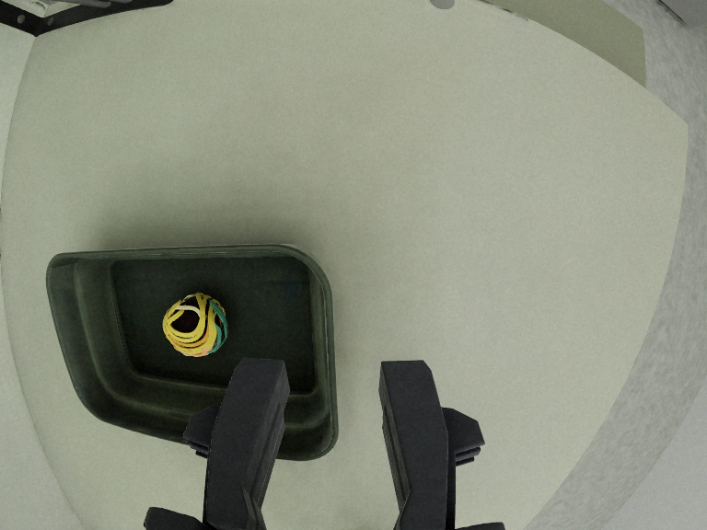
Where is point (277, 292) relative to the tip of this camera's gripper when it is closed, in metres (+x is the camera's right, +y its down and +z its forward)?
(-0.034, -0.029, 0.057)

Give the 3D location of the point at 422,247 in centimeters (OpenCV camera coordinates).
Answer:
(3.6, -0.9, 16.5)

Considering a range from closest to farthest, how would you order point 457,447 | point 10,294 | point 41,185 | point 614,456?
point 457,447 < point 41,185 < point 10,294 < point 614,456

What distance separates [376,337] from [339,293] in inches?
1.29

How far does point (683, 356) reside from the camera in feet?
3.133

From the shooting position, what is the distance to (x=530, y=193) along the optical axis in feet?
0.513

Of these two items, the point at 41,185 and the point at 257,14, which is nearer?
the point at 257,14

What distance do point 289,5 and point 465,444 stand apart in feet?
0.732

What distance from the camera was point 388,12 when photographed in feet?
0.457

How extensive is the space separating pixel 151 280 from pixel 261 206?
8.6 centimetres

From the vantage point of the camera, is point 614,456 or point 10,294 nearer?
point 10,294

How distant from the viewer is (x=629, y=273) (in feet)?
0.532

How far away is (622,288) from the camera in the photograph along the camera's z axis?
0.164 m

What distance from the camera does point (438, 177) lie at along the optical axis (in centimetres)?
15.7

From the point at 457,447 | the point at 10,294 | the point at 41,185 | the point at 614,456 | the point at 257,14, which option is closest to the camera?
the point at 457,447

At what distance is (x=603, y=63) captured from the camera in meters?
0.136

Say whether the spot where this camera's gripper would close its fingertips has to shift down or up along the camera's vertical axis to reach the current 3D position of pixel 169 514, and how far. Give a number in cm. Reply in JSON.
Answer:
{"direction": "down", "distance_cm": 1.8}

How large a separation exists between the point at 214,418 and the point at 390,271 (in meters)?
0.111

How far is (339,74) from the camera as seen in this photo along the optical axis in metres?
0.148

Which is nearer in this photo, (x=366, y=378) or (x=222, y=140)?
(x=222, y=140)

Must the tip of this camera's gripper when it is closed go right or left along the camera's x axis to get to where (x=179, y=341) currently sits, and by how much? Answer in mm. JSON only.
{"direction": "left", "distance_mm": 84}

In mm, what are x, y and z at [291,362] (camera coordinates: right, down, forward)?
(-36, 57, 178)

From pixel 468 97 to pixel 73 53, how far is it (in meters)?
0.290

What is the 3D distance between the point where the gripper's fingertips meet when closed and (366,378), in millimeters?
74

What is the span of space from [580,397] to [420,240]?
6.81 inches

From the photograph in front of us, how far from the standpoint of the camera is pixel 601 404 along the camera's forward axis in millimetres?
183

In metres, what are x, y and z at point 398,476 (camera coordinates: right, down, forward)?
(0.013, 0.061, 0.078)
